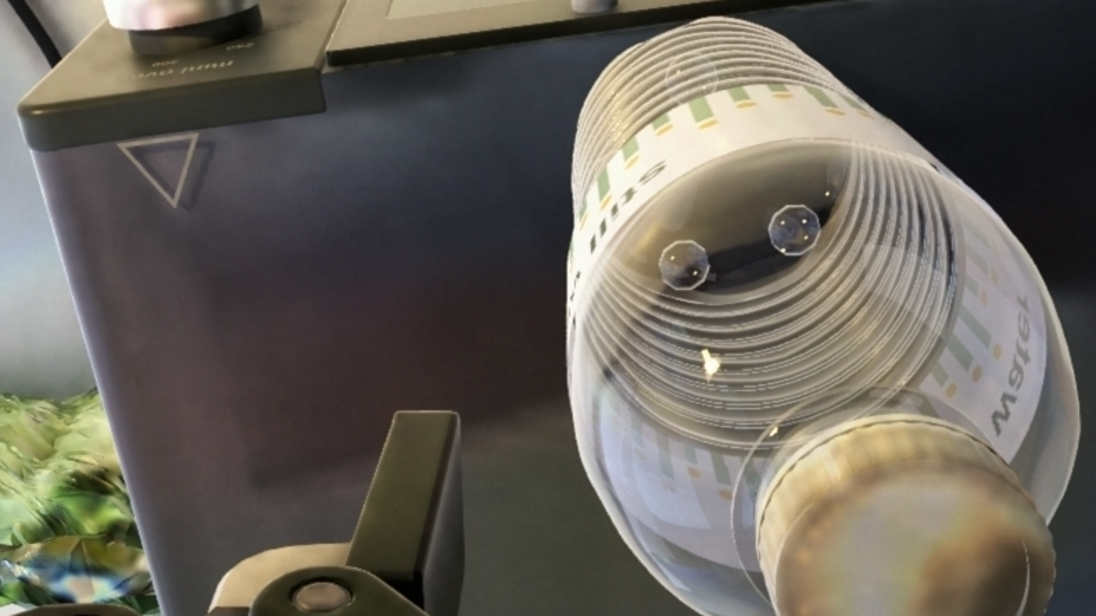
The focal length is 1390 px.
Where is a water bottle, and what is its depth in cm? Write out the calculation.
Pixel: (719, 229)
Endpoints: (642, 563), (950, 171)
Size in the image = √((950 − 642)² + (563 − 171)²) = 499 px
True size ≈ 6.0 cm
Depth = focal length × true size / size in the image = 1390 × 6.0 / 499 = 16.7 cm
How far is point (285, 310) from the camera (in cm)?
33.5
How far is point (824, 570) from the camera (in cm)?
13.4
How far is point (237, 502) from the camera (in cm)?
35.5
